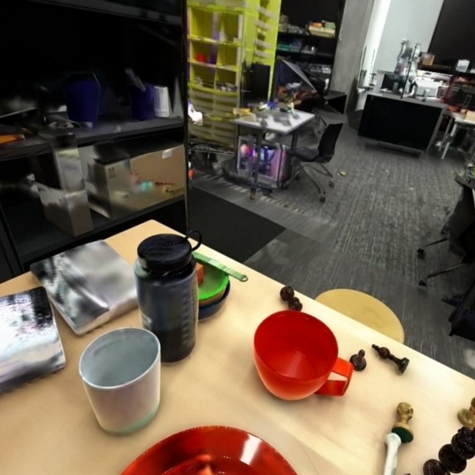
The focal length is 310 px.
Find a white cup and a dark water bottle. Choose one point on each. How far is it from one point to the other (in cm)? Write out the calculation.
White cup: pixel (134, 367), depth ≈ 47.7 cm
Dark water bottle: pixel (160, 316), depth ≈ 46.4 cm
Offset in the image plane ≈ 9.1 cm
Depth offset = 47.7 − 46.4 = 1.3 cm
Straight-line distance = √(offset in the image plane² + depth offset²) = √(9.1² + 1.3²) = 9.2 cm
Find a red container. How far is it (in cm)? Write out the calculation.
Location: (290, 373)
Edge pixels: (299, 311), (306, 396)
Size in the image = √((306 − 299)² + (396 − 311)²) = 85 px
Real size ≈ 13.9 cm
Depth = focal length × real size ÷ size in the image = 310 × 13.9 ÷ 85 = 50.7 cm
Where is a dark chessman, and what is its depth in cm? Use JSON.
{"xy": [399, 363], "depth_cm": 56.9}
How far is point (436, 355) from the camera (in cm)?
190.6
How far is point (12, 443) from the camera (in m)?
0.40
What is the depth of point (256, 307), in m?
0.67
